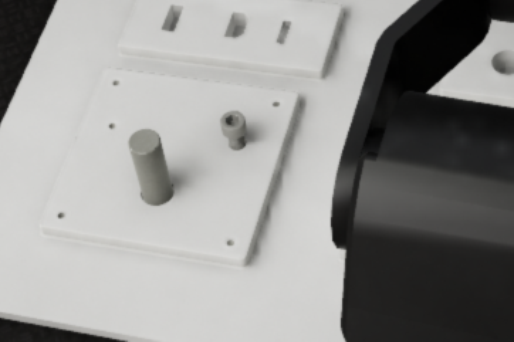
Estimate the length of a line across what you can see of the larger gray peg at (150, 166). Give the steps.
Real size ~ 1.6 cm
Edge pixels: (134, 171), (166, 163)
Size in pixels = sqrt((166 - 134)**2 + (171 - 163)**2) = 33 px
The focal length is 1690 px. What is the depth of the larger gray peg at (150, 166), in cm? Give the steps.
Depth = focal length * real size / size in pixels = 1690 * 1.6 / 33 = 81.9 cm
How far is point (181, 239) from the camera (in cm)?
84.1
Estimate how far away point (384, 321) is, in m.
0.43
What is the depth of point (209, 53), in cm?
92.0
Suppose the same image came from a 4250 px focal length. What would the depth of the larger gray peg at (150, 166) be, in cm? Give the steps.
Depth = focal length * real size / size in pixels = 4250 * 1.6 / 33 = 206.1 cm
